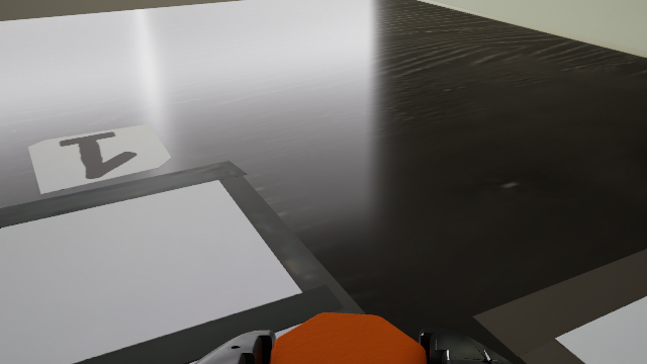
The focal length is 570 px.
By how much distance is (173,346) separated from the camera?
15.7cm

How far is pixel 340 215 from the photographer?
0.721 ft

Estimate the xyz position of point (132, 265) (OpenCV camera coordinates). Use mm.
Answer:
(-64, 28, 190)

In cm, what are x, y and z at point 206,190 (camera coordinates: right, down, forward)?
(-4.9, 0.4, 23.8)

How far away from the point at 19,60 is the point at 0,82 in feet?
0.19

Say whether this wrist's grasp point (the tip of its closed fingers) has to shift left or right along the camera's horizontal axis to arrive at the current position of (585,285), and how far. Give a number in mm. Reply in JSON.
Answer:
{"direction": "right", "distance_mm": 80}

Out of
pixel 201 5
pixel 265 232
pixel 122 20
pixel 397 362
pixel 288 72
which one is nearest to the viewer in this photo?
pixel 397 362

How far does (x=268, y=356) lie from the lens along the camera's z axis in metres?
0.11

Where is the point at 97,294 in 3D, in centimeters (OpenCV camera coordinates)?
(-7.0, 3.5, 17.6)

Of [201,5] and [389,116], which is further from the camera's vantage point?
[201,5]

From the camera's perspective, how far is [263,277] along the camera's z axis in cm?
18.4

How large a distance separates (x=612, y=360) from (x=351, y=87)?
246 millimetres

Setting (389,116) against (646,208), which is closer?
(646,208)

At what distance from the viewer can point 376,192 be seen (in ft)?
0.78

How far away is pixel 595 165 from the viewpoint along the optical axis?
0.854 ft

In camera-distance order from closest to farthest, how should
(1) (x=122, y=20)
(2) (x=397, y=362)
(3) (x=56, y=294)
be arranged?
(2) (x=397, y=362)
(3) (x=56, y=294)
(1) (x=122, y=20)

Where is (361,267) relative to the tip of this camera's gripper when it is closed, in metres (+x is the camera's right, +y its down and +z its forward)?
(0.009, -0.005, 0.071)

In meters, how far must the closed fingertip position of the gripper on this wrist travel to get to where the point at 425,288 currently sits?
0.07

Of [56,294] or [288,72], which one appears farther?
[288,72]

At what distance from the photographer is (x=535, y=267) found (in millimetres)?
190

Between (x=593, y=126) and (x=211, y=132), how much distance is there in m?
0.20

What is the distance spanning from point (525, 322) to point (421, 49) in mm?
323

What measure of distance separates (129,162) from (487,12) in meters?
0.45

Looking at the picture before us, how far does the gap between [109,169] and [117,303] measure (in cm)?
10.0

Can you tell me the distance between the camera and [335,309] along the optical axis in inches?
6.70

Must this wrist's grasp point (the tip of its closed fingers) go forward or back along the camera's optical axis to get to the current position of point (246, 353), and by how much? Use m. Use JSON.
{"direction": "back", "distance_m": 0.020}

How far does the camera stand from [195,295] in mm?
176
